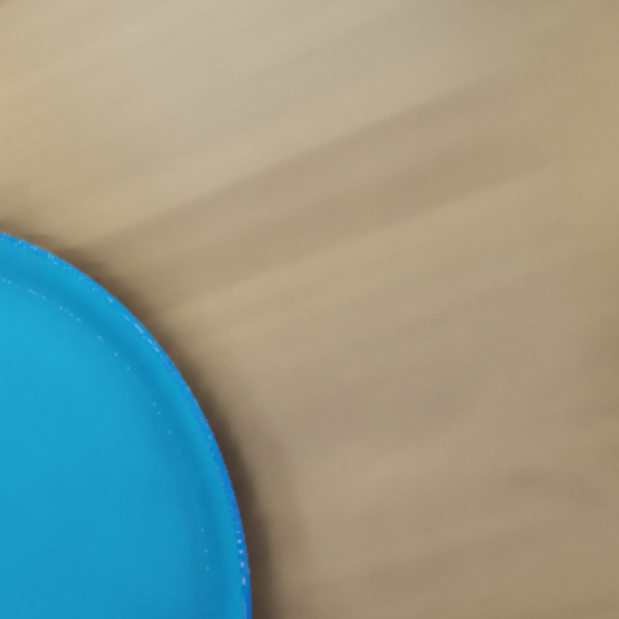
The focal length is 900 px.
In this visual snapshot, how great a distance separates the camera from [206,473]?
0.679ft

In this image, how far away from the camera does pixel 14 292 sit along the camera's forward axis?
8.74 inches

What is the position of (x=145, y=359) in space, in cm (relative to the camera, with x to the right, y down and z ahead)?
(-3.8, 1.2, 20.9)

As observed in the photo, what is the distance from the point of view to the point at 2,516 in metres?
0.223

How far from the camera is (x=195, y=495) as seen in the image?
21.2 cm

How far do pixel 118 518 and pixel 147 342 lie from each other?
44mm

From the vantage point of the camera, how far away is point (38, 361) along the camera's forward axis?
0.221 m

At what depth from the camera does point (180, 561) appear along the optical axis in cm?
21.3

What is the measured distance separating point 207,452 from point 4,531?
0.199 ft

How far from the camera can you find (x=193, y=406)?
0.203 metres

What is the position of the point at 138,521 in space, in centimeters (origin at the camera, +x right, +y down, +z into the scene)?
(-4.1, 5.0, 21.6)

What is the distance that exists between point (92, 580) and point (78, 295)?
68mm

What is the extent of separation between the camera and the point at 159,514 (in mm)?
214

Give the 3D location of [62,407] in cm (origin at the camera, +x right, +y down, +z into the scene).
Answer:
(-6.1, 2.4, 22.0)

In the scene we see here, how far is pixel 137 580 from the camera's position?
21.6 centimetres

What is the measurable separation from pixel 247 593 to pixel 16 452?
2.66 inches
